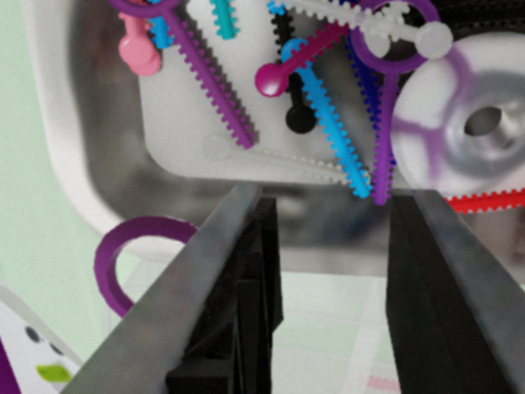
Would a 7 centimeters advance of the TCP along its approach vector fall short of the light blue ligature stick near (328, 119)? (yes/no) yes
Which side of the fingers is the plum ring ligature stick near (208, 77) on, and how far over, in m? Just about 0.041 meters to the left.
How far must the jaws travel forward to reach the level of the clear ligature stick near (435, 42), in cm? 8.8 centimeters along the approach axis.
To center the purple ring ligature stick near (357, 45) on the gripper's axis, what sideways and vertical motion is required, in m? It's 0.007 meters to the right and 0.029 meters up in the gripper's frame.
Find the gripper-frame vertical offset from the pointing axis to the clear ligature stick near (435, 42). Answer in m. For the arm to point straight at the clear ligature stick near (435, 42), its up/down shift in the end effector's frame is 0.030 meters up.
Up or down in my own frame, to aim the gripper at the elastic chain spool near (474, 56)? You'd move up.
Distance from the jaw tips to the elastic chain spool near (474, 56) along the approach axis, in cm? Around 9.5 centimeters to go.
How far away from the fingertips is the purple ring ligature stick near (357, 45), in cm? My estimate: 9.9 centimeters.
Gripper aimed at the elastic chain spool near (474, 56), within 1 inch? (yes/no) no
